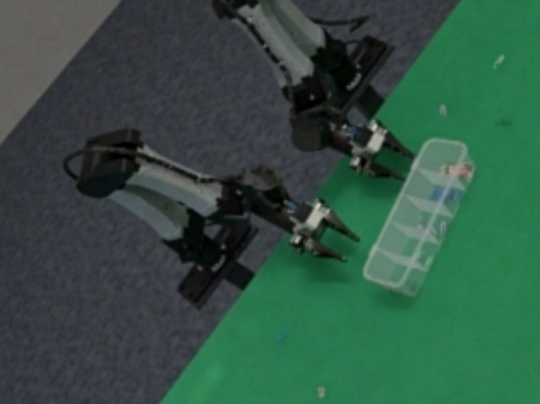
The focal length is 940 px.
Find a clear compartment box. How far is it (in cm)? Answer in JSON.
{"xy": [424, 190], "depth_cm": 161.6}
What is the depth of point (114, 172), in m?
1.601
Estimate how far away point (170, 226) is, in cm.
179.7
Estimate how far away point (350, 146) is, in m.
1.713
